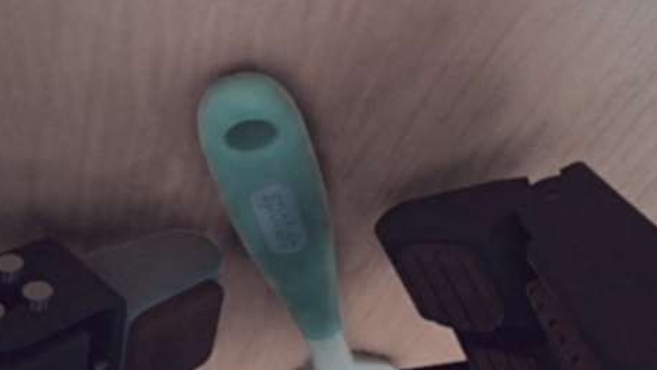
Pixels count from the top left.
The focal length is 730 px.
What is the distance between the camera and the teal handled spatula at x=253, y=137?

109 mm

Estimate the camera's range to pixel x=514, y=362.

127 mm

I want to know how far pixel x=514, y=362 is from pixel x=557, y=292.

37 mm

